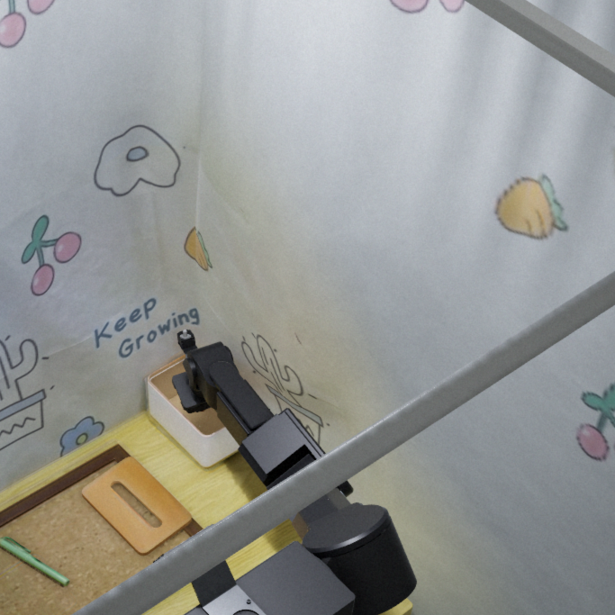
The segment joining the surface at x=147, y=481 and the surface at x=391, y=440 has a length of 1.63m.
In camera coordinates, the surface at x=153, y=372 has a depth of 2.41m.
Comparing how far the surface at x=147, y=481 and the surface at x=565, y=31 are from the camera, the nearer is the surface at x=565, y=31.
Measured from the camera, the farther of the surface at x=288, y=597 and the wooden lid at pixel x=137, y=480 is the wooden lid at pixel x=137, y=480.
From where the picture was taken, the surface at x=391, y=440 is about 0.73m away.
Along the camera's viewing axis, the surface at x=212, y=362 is 2.22m out.
